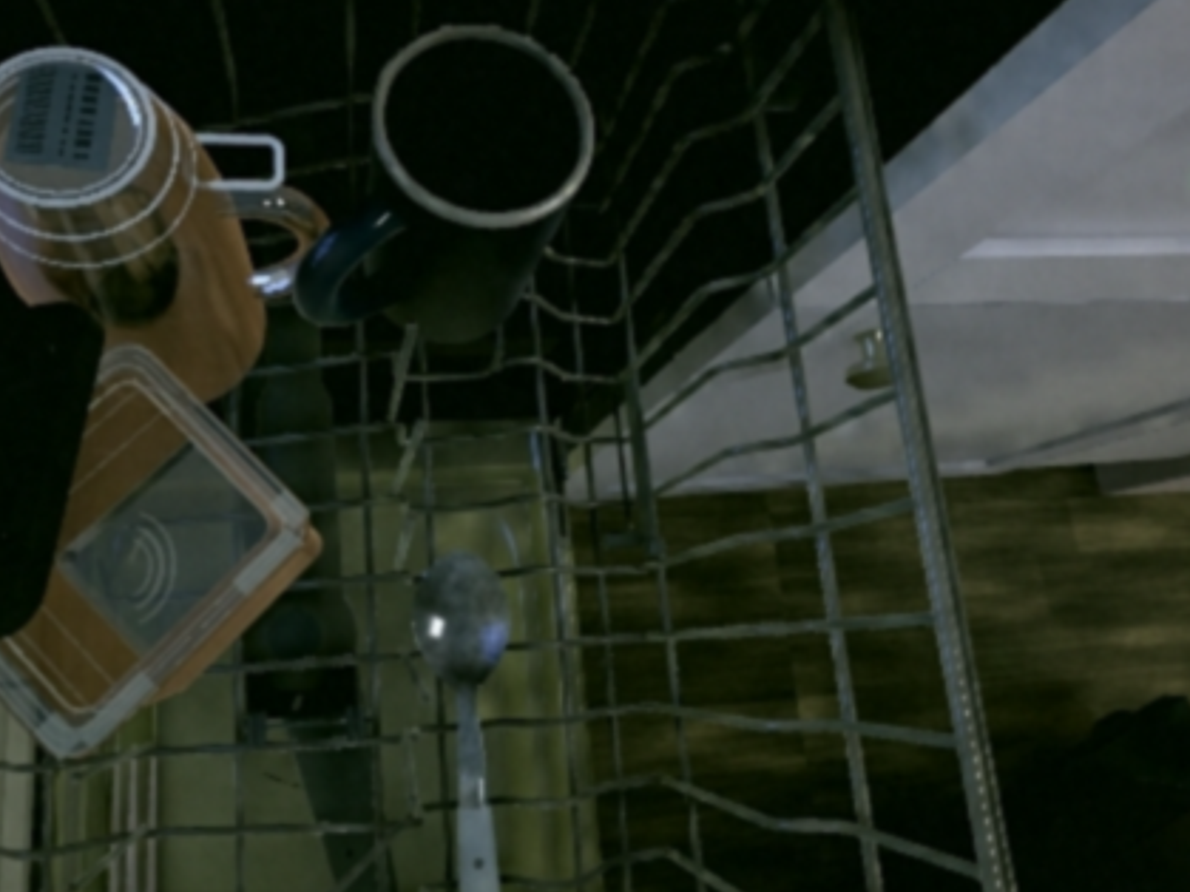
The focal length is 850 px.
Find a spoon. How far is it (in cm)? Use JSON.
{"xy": [461, 649], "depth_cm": 36.4}
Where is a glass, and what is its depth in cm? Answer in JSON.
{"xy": [134, 231], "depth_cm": 24.0}
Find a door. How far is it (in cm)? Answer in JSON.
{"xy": [1072, 353], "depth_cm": 56.3}
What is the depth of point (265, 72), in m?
0.845
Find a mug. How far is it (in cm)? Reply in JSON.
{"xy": [509, 169], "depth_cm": 27.2}
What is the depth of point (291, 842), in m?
0.671
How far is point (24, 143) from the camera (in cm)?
22.7
